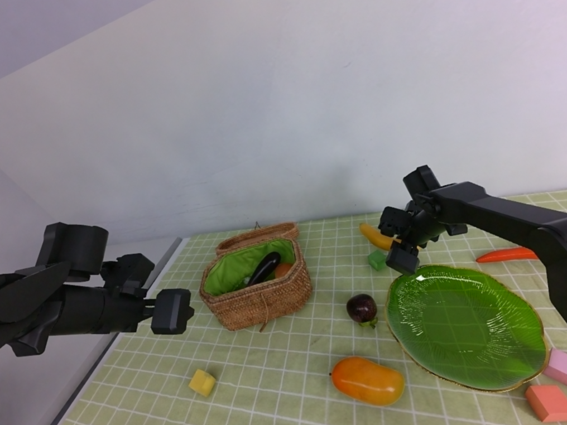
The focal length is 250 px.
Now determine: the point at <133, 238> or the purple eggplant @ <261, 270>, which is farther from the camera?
the point at <133, 238>
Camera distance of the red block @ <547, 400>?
about 34.8 cm
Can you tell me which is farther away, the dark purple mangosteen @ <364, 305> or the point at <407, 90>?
the point at <407, 90>
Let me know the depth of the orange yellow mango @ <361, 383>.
about 41.0 cm
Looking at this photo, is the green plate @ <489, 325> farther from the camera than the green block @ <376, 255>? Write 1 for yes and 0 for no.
0
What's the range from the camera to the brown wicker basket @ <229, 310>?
about 57.6 cm
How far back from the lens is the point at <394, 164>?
about 72.2 cm
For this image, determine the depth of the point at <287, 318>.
about 60.9 cm
